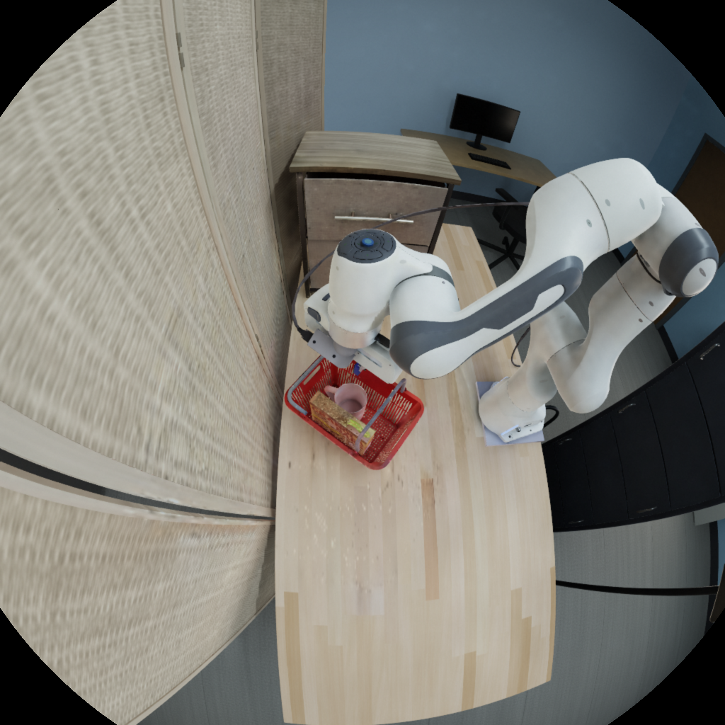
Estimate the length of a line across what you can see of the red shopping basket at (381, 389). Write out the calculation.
True size: about 27.6 cm
Edge pixels: (308, 366), (406, 438)
Size in pixels = sqrt((406 - 308)^2 + (438 - 366)^2) = 122 px
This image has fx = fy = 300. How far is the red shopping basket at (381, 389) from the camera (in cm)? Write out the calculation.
Depth = focal length * true size / size in pixels = 300 * 27.6 / 122 = 67.9 cm
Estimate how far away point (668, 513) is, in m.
0.42
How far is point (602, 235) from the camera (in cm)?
23.8
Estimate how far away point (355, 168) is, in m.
0.59
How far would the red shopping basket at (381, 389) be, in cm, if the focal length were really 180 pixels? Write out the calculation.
Depth = focal length * true size / size in pixels = 180 * 27.6 / 122 = 40.7 cm
